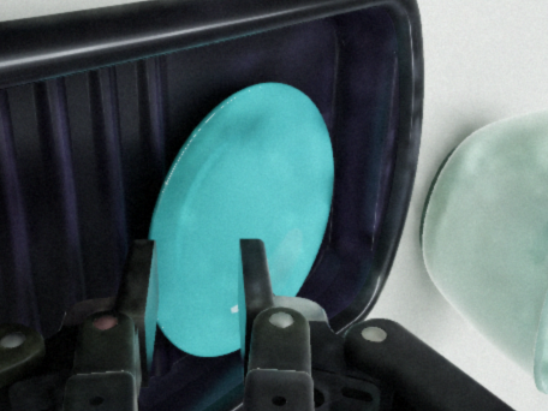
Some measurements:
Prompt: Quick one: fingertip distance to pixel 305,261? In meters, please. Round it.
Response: 0.10

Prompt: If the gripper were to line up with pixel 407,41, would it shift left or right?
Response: right

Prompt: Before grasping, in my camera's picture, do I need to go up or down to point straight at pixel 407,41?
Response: up

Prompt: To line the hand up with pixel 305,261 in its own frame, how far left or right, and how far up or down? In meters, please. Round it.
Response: 0.04 to the right, 0.04 down

